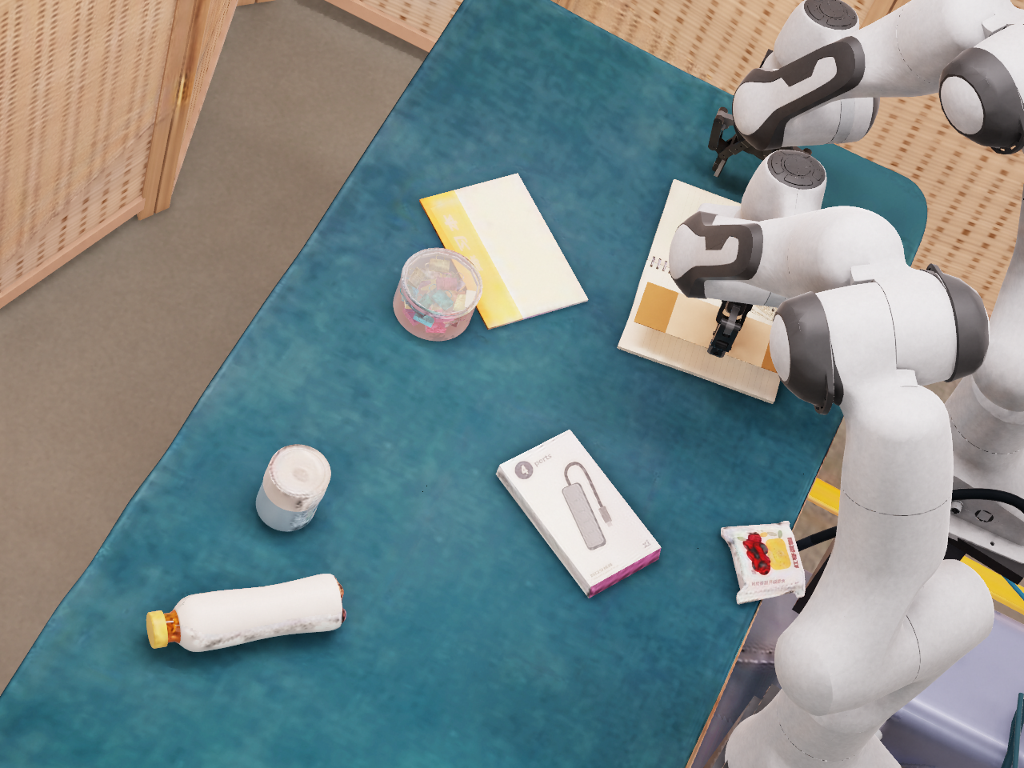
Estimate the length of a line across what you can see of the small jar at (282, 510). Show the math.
Actual span ≈ 6.8 cm
Edge pixels: (256, 500), (310, 521)
Span in pixels = √((310 - 256)² + (521 - 500)²) = 58 px
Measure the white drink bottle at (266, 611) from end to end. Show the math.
Actual span ≈ 19.8 cm
Edge pixels: (167, 627), (342, 600)
Span in pixels = √((342 - 167)² + (627 - 600)²) = 177 px
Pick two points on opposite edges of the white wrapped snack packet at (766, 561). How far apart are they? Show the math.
Actual span ≈ 8.0 cm
Edge pixels: (734, 565), (799, 558)
Span in pixels = √((799 - 734)² + (565 - 558)²) = 65 px
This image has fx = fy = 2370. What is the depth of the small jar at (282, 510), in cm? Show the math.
Distance = focal length · actual span / span in pixels = 2370 · 6.8 / 58 = 277.9 cm
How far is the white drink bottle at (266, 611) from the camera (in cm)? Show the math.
Distance = focal length · actual span / span in pixels = 2370 · 19.8 / 177 = 265.1 cm
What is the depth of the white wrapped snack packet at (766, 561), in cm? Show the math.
Distance = focal length · actual span / span in pixels = 2370 · 8.0 / 65 = 291.7 cm
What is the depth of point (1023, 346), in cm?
266.4
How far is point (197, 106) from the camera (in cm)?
393.6
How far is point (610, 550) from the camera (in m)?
2.84
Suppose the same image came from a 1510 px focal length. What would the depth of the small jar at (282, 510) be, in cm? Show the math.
Distance = focal length · actual span / span in pixels = 1510 · 6.8 / 58 = 177.0 cm
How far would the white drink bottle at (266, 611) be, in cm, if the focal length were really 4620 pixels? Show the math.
Distance = focal length · actual span / span in pixels = 4620 · 19.8 / 177 = 516.8 cm
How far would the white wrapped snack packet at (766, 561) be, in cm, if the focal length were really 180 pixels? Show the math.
Distance = focal length · actual span / span in pixels = 180 · 8.0 / 65 = 22.2 cm
